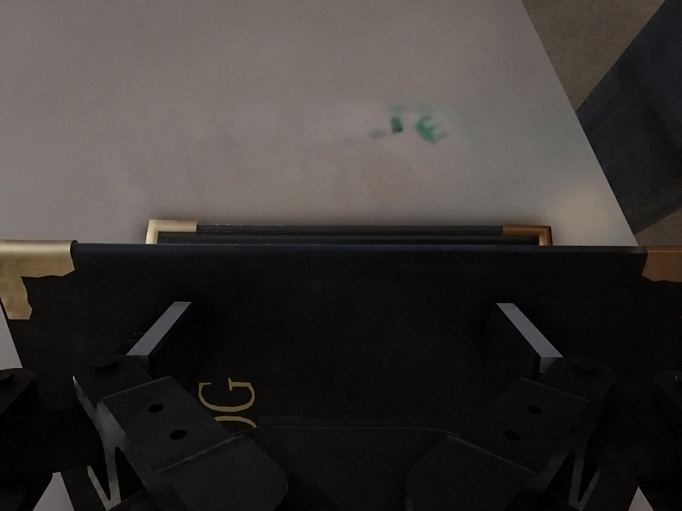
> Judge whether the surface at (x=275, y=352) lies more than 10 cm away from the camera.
Yes
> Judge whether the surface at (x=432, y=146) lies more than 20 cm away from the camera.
Yes
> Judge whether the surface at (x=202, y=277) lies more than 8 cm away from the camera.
Yes
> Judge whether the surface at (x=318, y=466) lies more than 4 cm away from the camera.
Yes
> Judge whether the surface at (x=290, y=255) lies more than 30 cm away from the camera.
No
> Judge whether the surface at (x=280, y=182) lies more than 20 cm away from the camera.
Yes
